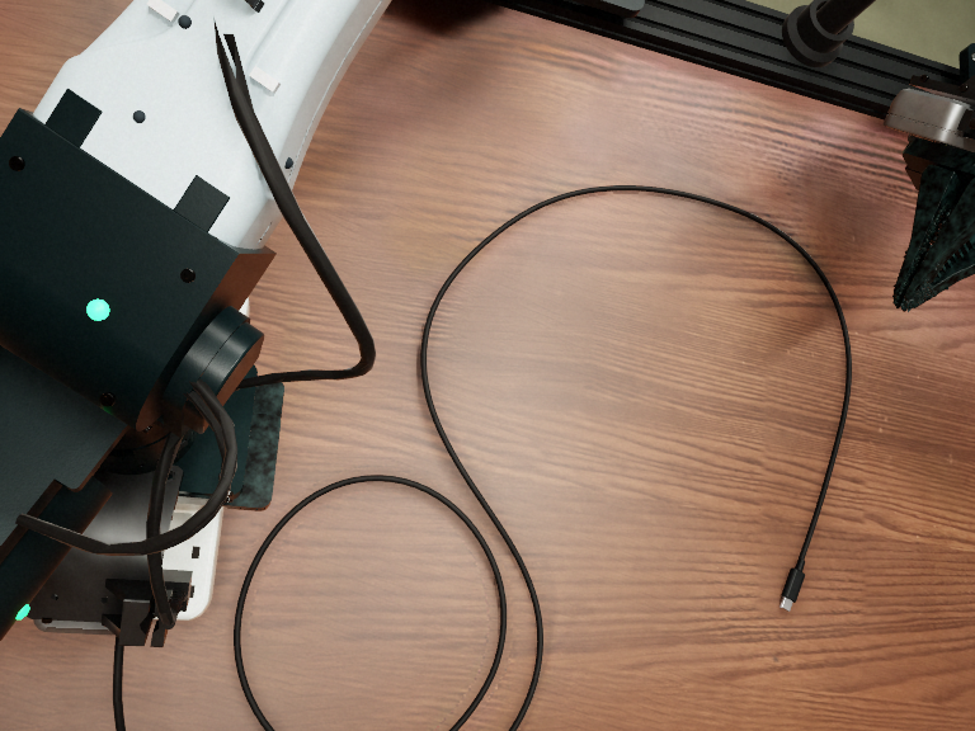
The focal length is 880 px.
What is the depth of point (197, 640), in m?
0.526
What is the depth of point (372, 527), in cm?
57.0
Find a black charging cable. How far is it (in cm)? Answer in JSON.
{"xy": [427, 383], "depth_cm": 59.0}
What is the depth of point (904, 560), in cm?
67.6
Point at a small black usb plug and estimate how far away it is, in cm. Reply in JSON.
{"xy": [792, 585], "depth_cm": 63.6}
